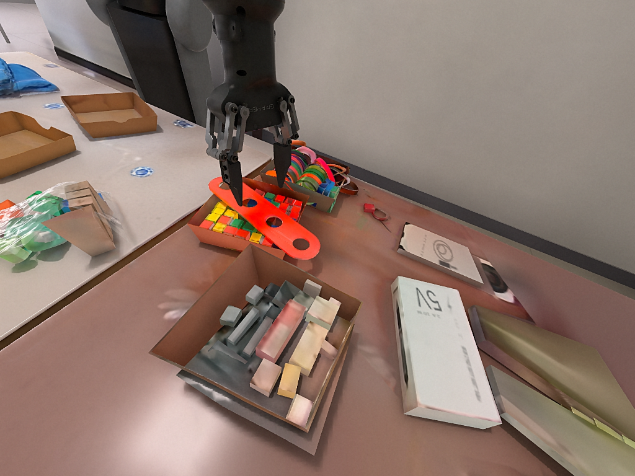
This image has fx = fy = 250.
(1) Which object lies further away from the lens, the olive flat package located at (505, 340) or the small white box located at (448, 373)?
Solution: the olive flat package
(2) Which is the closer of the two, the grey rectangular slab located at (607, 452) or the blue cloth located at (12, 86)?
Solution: the grey rectangular slab
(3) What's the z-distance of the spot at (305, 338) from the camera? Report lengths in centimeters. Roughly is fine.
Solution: 22cm
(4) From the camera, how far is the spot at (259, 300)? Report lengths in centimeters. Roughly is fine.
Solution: 26cm
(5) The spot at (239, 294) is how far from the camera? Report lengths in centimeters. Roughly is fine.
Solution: 27cm
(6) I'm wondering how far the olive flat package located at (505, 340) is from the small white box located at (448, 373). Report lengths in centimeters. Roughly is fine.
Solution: 11cm
